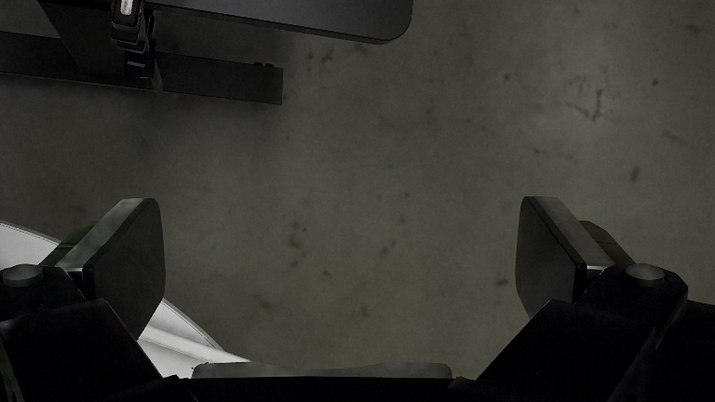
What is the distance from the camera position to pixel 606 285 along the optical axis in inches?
3.99

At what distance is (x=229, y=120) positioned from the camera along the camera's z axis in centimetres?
139.1

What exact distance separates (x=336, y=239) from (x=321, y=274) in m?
0.076

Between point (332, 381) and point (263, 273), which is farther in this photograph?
point (263, 273)

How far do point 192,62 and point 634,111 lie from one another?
966 mm

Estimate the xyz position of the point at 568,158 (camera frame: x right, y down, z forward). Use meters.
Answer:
(0.459, -0.092, 1.571)

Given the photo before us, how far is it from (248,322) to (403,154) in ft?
1.505

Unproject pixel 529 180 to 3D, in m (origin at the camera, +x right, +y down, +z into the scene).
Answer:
(0.368, -0.045, 1.548)

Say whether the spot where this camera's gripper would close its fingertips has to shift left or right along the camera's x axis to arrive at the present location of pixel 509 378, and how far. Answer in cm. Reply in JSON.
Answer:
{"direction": "right", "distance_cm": 1.8}

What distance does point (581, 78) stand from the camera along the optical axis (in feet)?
5.172

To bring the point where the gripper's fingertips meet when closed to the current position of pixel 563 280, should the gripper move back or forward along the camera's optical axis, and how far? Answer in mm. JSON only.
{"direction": "back", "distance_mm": 41}

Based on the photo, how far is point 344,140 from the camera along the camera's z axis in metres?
1.447

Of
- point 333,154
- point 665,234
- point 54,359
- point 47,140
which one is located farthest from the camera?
point 665,234

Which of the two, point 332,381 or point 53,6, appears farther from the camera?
point 53,6

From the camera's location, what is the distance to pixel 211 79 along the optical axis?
131.8cm

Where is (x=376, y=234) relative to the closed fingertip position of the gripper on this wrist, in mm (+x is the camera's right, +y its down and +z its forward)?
(42, 62, 1309)

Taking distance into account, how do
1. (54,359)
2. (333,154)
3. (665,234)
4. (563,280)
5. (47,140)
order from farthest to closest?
(665,234), (333,154), (47,140), (563,280), (54,359)

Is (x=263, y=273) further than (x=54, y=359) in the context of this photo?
Yes

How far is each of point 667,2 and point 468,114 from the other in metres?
0.548

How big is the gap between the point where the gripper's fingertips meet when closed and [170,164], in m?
1.260

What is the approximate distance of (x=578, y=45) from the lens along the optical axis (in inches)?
61.96

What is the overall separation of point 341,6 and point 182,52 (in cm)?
91.2

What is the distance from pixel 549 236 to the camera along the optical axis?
0.124 metres

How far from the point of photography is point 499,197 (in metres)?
1.532

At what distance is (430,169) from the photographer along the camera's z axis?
1.493 metres

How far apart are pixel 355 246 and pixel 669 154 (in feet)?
2.491

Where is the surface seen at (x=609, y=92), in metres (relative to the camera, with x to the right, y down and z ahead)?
(0.556, -0.239, 1.594)
